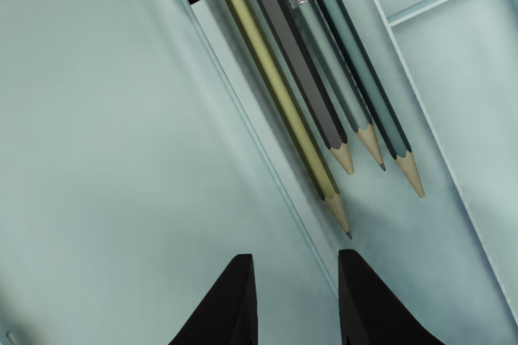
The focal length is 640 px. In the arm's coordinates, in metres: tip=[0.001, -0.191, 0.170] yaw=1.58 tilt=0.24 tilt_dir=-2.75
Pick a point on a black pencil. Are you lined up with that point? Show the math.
Black pencil: at (328, 129)
Where the gripper would land: (317, 124)
Gap right in the image ≈ 0.004 m
Gap up in the image ≈ -0.001 m
Image right, in the arm's axes = (cos(yaw), sin(yaw)) = (cos(1.58), sin(1.58)) = (-0.009, 1.000)
Image up, in the arm's axes = (-sin(yaw), cos(yaw)) = (-1.000, -0.009)
Move = gap right * image right + gap up * image up = 0.004 * (-0.009, 1.000) + (-0.001) * (-1.000, -0.009) = (0.001, 0.004) m
Goal = tip + move = (0.001, -0.191) + (0.001, 0.004) = (0.002, -0.187) m
Distance to move = sqrt(0.001^2 + 0.004^2) = 0.004 m
Lined up (within 0.02 m)? 0.004 < 0.02, so yes
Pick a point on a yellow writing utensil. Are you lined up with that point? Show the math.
Yellow writing utensil: at (280, 91)
Where the gripper would land: (317, 124)
Gap right in the image ≈ -0.012 m
Gap up in the image ≈ 0.011 m
Image right, in the arm's axes = (cos(yaw), sin(yaw)) = (cos(1.58), sin(1.58)) = (-0.009, 1.000)
Image up, in the arm's axes = (-sin(yaw), cos(yaw)) = (-1.000, -0.009)
Move = gap right * image right + gap up * image up = -0.012 * (-0.009, 1.000) + 0.011 * (-1.000, -0.009) = (-0.011, -0.012) m
Goal = tip + move = (0.001, -0.191) + (-0.011, -0.012) = (-0.010, -0.203) m
Distance to move = sqrt((-0.011)^2 + (-0.012)^2) = 0.016 m
Lined up (within 0.02 m)? 0.016 < 0.02, so yes
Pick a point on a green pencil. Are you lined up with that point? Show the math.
Green pencil: at (341, 24)
Where the gripper would land: (317, 124)
Gap right in the image ≈ 0.009 m
Gap up in the image ≈ 0.033 m
Image right, in the arm's axes = (cos(yaw), sin(yaw)) = (cos(1.58), sin(1.58)) = (-0.009, 1.000)
Image up, in the arm's axes = (-sin(yaw), cos(yaw)) = (-1.000, -0.009)
Move = gap right * image right + gap up * image up = 0.009 * (-0.009, 1.000) + 0.033 * (-1.000, -0.009) = (-0.033, 0.009) m
Goal = tip + move = (0.001, -0.191) + (-0.033, 0.009) = (-0.032, -0.182) m
Distance to move = sqrt((-0.033)^2 + 0.009^2) = 0.034 m
Lined up (within 0.02 m)? 0.034 >= 0.02, so no
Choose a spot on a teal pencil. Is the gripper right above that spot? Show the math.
Teal pencil: at (313, 24)
Where the gripper would land: (317, 124)
Gap right in the image ≈ 0.000 m
Gap up in the image ≈ 0.033 m
Image right, in the arm's axes = (cos(yaw), sin(yaw)) = (cos(1.58), sin(1.58)) = (-0.009, 1.000)
Image up, in the arm's axes = (-sin(yaw), cos(yaw)) = (-1.000, -0.009)
Move = gap right * image right + gap up * image up = 0.000 * (-0.009, 1.000) + 0.033 * (-1.000, -0.009) = (-0.033, 0.000) m
Goal = tip + move = (0.001, -0.191) + (-0.033, 0.000) = (-0.032, -0.191) m
Distance to move = sqrt((-0.033)^2 + 0.000^2) = 0.033 m
Lined up (within 0.02 m)? 0.033 >= 0.02, so no
